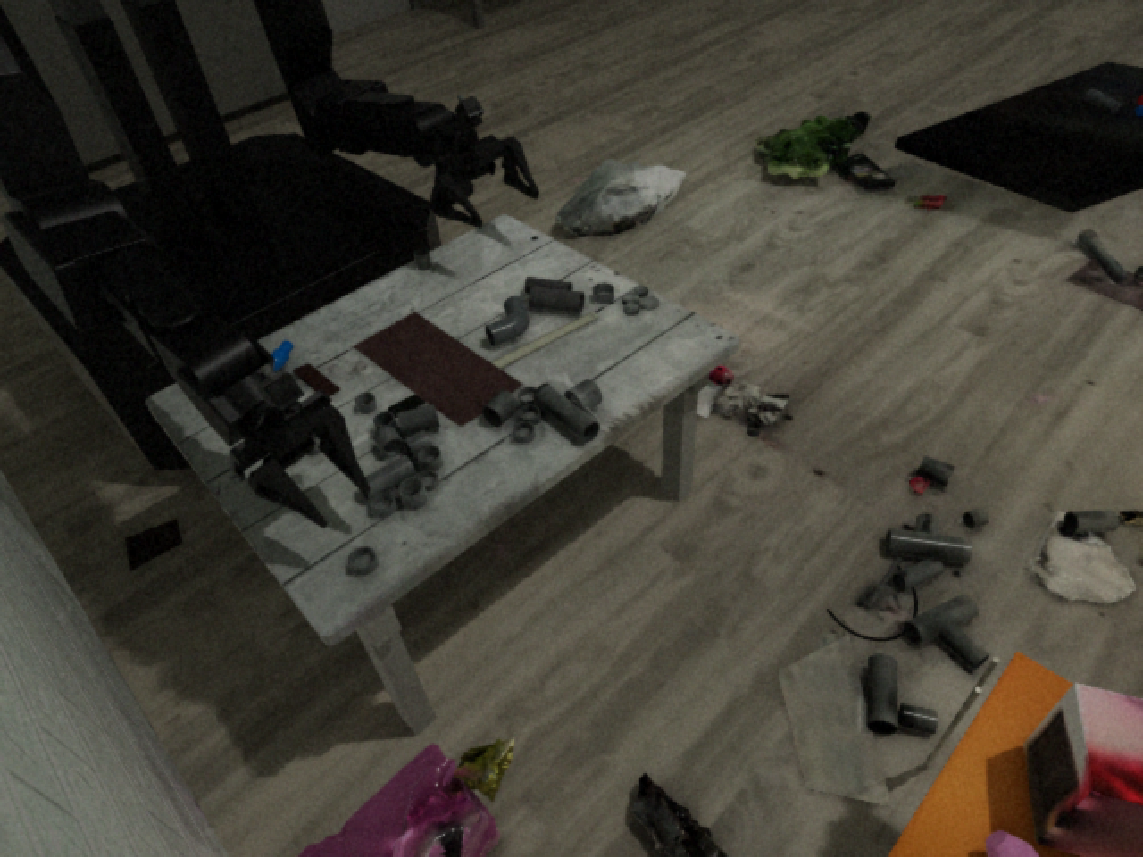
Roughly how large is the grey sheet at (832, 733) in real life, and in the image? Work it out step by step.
Actual size: about 17.0 cm
Opposite edges: (813, 653), (848, 798)
Apparent size = sqrt((848 - 813)^2 + (798 - 653)^2) = 149 px
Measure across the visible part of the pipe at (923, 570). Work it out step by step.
Actual size: about 6.5 cm
Opposite edges: (894, 584), (940, 563)
Apparent size = sqrt((940 - 894)^2 + (584 - 563)^2) = 51 px
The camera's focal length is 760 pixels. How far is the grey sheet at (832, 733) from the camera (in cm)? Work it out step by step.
Depth = focal length * actual size / apparent size = 760 * 17.0 / 149 = 86.7 cm
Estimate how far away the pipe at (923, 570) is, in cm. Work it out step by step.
Depth = focal length * actual size / apparent size = 760 * 6.5 / 51 = 96.9 cm
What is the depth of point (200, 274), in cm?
122.1
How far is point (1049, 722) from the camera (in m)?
0.546
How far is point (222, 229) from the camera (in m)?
1.322
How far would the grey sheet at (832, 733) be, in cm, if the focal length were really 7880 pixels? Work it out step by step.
Depth = focal length * actual size / apparent size = 7880 * 17.0 / 149 = 899.1 cm
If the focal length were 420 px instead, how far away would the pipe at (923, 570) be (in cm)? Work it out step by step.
Depth = focal length * actual size / apparent size = 420 * 6.5 / 51 = 53.5 cm
